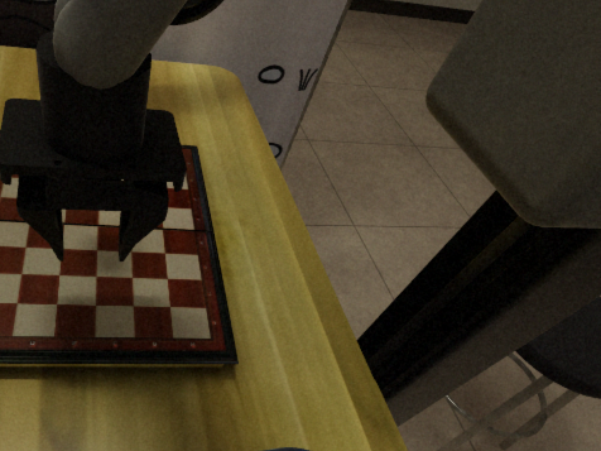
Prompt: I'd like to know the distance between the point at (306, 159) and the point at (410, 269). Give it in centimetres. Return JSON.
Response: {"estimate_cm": 70.7}

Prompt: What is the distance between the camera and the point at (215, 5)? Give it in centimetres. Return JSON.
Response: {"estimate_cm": 20.2}

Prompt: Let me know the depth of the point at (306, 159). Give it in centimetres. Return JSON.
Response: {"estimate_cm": 219.4}

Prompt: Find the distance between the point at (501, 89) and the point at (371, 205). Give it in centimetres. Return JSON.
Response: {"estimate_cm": 172.7}

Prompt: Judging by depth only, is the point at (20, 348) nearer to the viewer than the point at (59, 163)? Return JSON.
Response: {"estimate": false}

